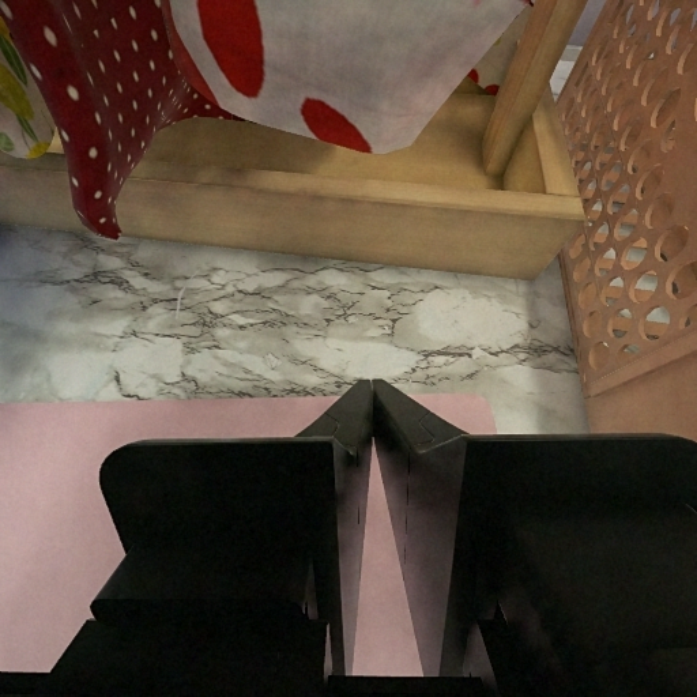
Input: Work out how far the spot at pixel (x=576, y=681) is from the camera's viewpoint. (Unit: cm) Digits only.
Output: 2.2
Input: Tell me the distance from the viewpoint to the spot at pixel (x=193, y=232). (Unit: cm) Digits only.
Output: 21.3
Input: The spot at pixel (x=74, y=343) from the spot at pixel (x=193, y=232), distance in cm? Digits only.
Output: 10.4
Input: What's the depth to the spot at pixel (x=74, y=343) in cm? Digits only.
Output: 19.1
Input: Out of the spot at pixel (x=309, y=202) and the spot at pixel (x=245, y=266), which is closer in?
Output: spot at pixel (x=309, y=202)
